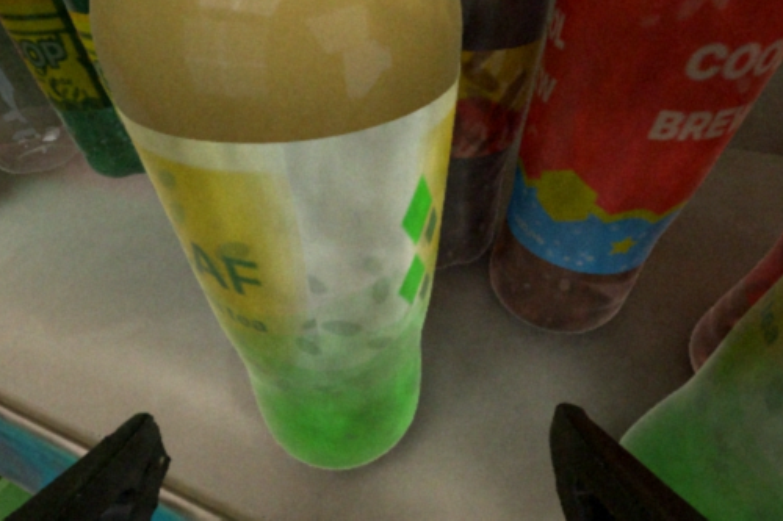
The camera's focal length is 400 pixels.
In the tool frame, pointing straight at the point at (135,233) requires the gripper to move down.
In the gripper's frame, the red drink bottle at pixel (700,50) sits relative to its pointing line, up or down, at 75 millimetres up.
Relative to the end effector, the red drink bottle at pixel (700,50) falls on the right.
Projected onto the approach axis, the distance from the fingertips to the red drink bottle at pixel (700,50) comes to 55 millimetres.
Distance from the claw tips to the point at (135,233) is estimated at 230 millimetres.
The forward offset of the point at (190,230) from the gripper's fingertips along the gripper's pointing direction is 6 millimetres.
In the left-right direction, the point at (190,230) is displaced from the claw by 30 millimetres to the left.
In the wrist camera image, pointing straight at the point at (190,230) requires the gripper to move up.
